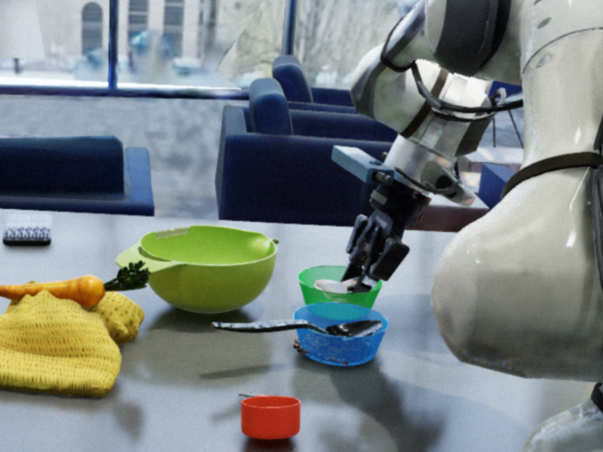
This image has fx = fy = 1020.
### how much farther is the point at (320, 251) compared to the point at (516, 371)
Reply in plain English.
Something like 40.6 inches.

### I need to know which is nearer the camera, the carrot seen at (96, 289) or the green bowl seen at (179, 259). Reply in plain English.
The carrot is nearer the lens.

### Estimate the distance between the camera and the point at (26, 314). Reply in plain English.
Close to 46.6 inches.

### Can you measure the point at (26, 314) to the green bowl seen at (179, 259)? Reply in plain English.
About 12.6 inches apart.

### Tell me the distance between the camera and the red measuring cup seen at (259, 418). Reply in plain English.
The red measuring cup seen at (259, 418) sits about 40.0 inches away.

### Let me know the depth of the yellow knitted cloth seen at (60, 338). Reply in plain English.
Roughly 45.9 inches from the viewpoint.

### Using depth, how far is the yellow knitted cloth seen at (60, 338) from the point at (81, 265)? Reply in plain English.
Straight line: 15.0 inches.

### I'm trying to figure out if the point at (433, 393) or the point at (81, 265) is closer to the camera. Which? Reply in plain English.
The point at (433, 393).

